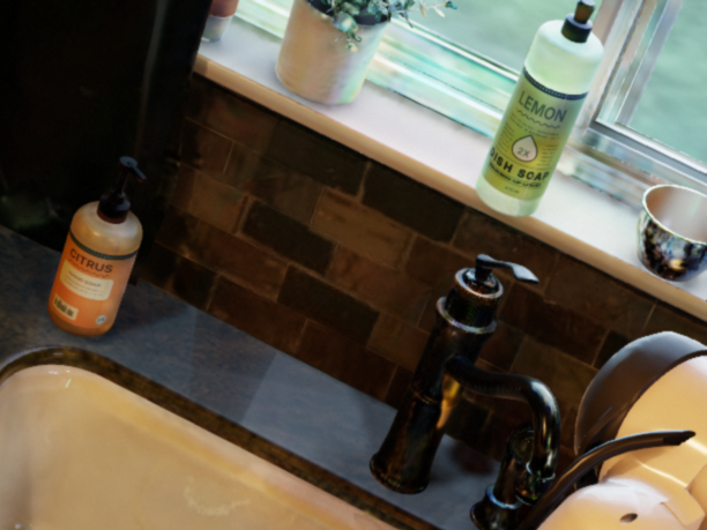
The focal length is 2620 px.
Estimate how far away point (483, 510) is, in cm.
243.9
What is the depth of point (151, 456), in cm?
249.0
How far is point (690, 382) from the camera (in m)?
1.58
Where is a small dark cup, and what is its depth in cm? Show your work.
Location: (664, 216)
Opposite edges: (671, 184), (671, 281)
Size in pixels = 281 − 184 = 97 px
Physical size ≈ 9.1 cm
Distance from the camera = focal length × physical size / size in pixels = 2620 × 9.1 / 97 = 245.8 cm
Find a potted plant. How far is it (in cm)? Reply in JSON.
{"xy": [348, 39], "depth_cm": 232.8}
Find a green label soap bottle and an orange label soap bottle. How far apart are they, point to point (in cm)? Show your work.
Green label soap bottle: pixel (512, 177), depth ≈ 233.4 cm
Orange label soap bottle: pixel (94, 311), depth ≈ 247.0 cm
Difference across the image ≈ 40.0 cm
Depth difference = 247.0 − 233.4 = 13.6 cm
Total distance = √(difference across the image² + depth difference²) = √(40.0² + 13.6²) = 42.2 cm
